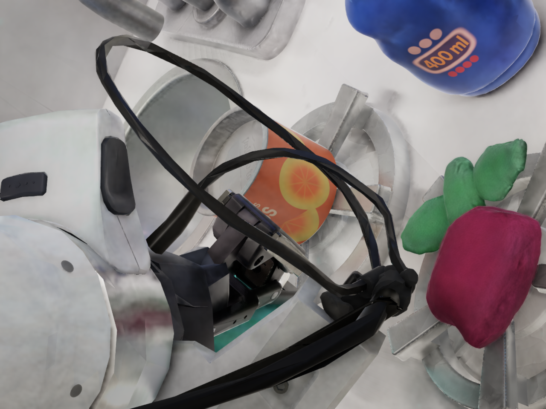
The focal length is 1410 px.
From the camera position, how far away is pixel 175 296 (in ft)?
1.895

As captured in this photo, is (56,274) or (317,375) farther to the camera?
(317,375)

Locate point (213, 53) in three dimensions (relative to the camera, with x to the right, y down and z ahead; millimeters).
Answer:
(-41, -105, 979)

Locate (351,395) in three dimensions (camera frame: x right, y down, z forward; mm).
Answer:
(42, 102, 755)

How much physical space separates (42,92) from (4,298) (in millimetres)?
614

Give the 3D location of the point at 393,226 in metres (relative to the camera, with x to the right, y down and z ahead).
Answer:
(0.046, 0.008, 0.538)

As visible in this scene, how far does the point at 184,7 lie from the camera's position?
999 millimetres

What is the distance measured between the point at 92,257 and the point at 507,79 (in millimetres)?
304

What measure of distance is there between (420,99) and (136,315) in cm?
31.7

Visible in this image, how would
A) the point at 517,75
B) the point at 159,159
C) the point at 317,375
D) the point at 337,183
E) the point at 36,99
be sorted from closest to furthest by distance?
the point at 159,159 < the point at 317,375 < the point at 337,183 < the point at 517,75 < the point at 36,99

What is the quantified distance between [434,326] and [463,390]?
3.4cm

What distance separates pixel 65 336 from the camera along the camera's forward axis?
1.593 ft

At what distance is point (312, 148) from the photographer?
781 millimetres

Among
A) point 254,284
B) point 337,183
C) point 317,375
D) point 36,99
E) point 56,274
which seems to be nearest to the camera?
point 56,274

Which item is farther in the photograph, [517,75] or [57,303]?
[517,75]

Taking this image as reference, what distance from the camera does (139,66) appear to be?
1054mm

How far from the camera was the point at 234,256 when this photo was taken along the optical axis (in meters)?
0.632

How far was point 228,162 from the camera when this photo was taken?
56.0 cm

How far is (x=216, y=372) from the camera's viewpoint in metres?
0.538

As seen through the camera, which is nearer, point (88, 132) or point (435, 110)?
point (88, 132)

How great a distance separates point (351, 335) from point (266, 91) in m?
0.447

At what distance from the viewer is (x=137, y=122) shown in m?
0.463

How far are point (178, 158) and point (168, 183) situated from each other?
0.020m
